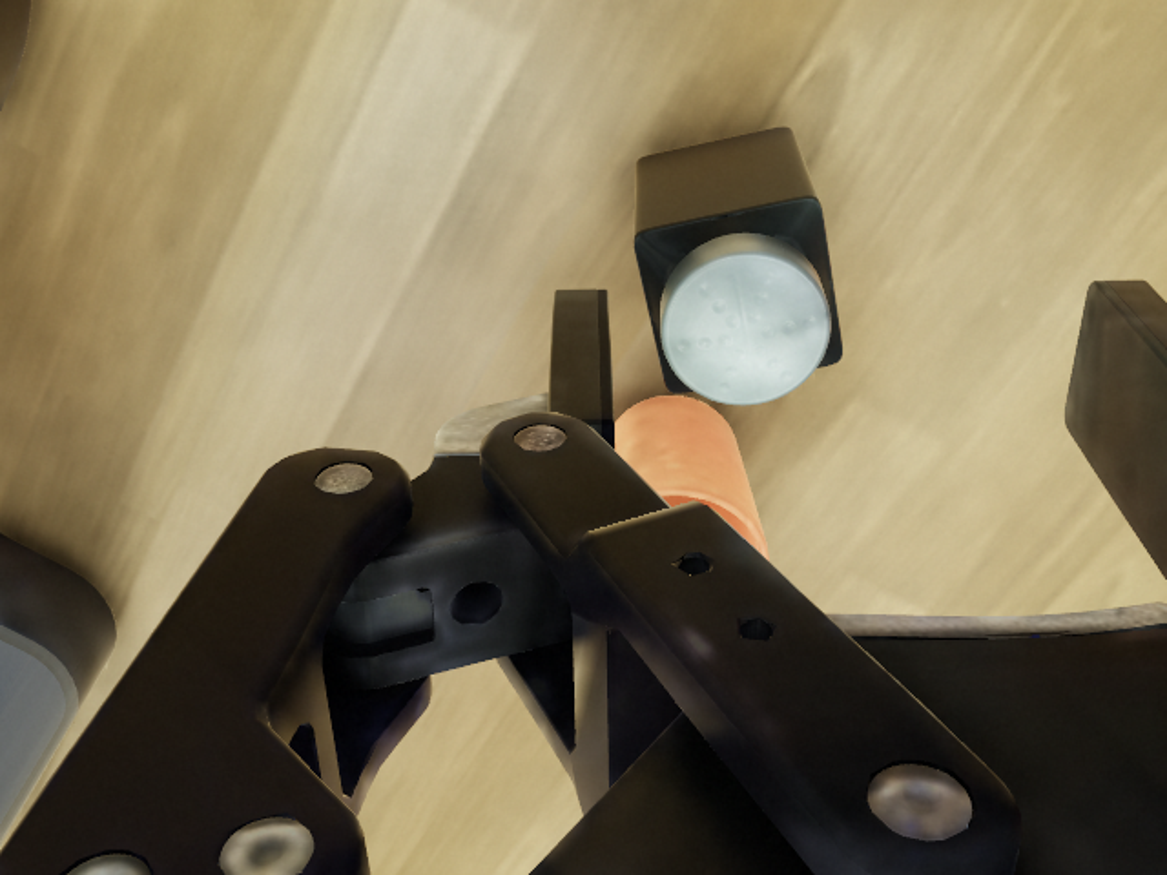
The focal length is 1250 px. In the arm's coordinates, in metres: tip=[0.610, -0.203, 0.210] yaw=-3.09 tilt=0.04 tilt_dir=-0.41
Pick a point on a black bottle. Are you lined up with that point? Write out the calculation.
Black bottle: at (744, 197)
Where the gripper would land: (764, 115)
Gap right in the image ≈ -0.007 m
Gap up in the image ≈ -0.004 m
Image right, in the arm's axes = (cos(yaw), sin(yaw)) = (cos(-3.09), sin(-3.09)) = (-0.999, -0.052)
Image up, in the arm's axes = (-sin(yaw), cos(yaw)) = (0.052, -0.999)
Move = gap right × image right + gap up × image up = -0.007 × (-0.999, -0.052) + (-0.004) × (0.052, -0.999) = (0.007, 0.004) m
New position = tip + move = (0.610, -0.203) + (0.007, 0.004) = (0.617, -0.199) m
Distance to move = √(0.007² + 0.004²) = 0.008 m
Lined up (within 0.02 m)? 0.008 < 0.02, so yes
